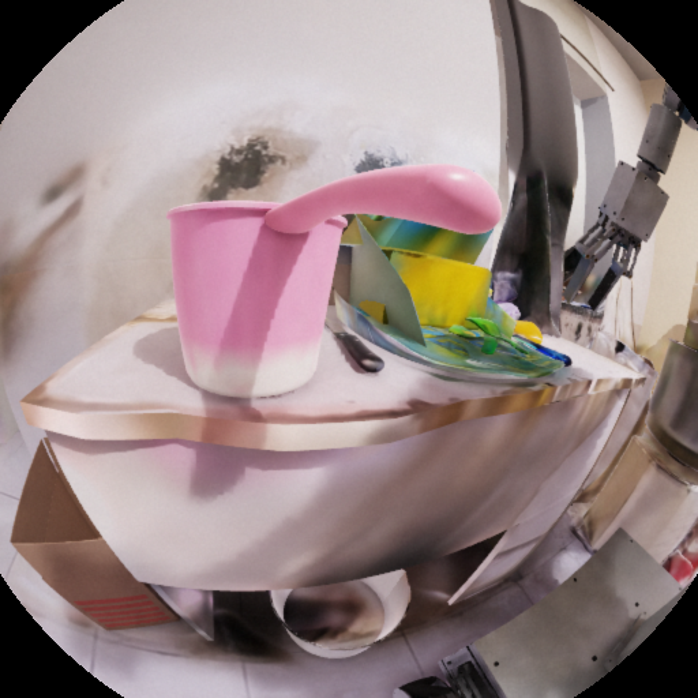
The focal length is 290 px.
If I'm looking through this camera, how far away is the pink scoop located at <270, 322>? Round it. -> 0.18 m
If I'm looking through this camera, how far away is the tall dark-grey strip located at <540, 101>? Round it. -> 0.49 m
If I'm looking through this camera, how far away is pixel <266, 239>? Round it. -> 0.15 m
